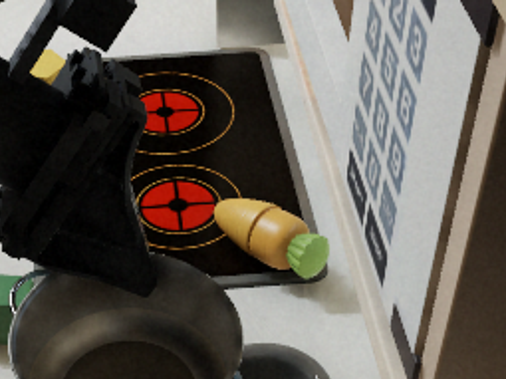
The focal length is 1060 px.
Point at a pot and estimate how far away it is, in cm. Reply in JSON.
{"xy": [114, 366], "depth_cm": 60.2}
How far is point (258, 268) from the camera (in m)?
0.706
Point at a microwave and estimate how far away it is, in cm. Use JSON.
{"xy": [427, 52], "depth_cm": 25.5}
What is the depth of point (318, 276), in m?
0.701
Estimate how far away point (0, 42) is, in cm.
91.6
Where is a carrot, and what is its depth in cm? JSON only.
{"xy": [235, 219], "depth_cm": 70.1}
